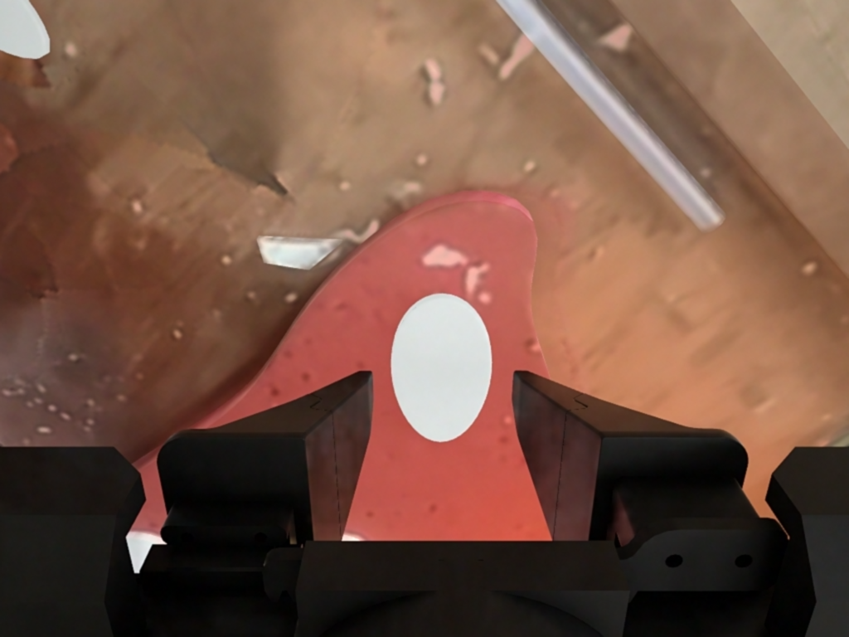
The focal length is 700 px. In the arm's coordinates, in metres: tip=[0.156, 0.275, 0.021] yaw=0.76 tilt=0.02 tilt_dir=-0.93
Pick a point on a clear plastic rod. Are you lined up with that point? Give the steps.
Clear plastic rod: pixel (698, 199)
Going straight down, the gripper lands at: (442, 366)
Gap right in the image ≈ 0.074 m
Gap up in the image ≈ 0.050 m
Image right, in the arm's axes = (cos(yaw), sin(yaw)) = (cos(0.76), sin(0.76)) = (0.725, 0.689)
Image up, in the arm's axes = (-sin(yaw), cos(yaw)) = (-0.689, 0.725)
Move = gap right * image right + gap up * image up = 0.074 * (0.725, 0.689) + 0.050 * (-0.689, 0.725) = (0.019, 0.087) m
New position = tip + move = (0.156, 0.275) + (0.019, 0.087) = (0.175, 0.362) m
Length of the move = sqrt(0.019^2 + 0.087^2) = 0.089 m
Lined up (within 0.02 m)? 0.089 >= 0.02, so no
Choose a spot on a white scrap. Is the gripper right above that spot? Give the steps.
White scrap: pixel (271, 252)
Going straight down, the gripper lands at: (442, 366)
Gap right in the image ≈ -0.053 m
Gap up in the image ≈ 0.031 m
Image right, in the arm's axes = (cos(yaw), sin(yaw)) = (cos(0.76), sin(0.76)) = (0.725, 0.689)
Image up, in the arm's axes = (-sin(yaw), cos(yaw)) = (-0.689, 0.725)
Move = gap right * image right + gap up * image up = -0.053 * (0.725, 0.689) + 0.031 * (-0.689, 0.725) = (-0.060, -0.014) m
New position = tip + move = (0.156, 0.275) + (-0.060, -0.014) = (0.096, 0.261) m
Length of the move = sqrt((-0.060)^2 + (-0.014)^2) = 0.062 m
Lined up (within 0.02 m)? 0.062 >= 0.02, so no
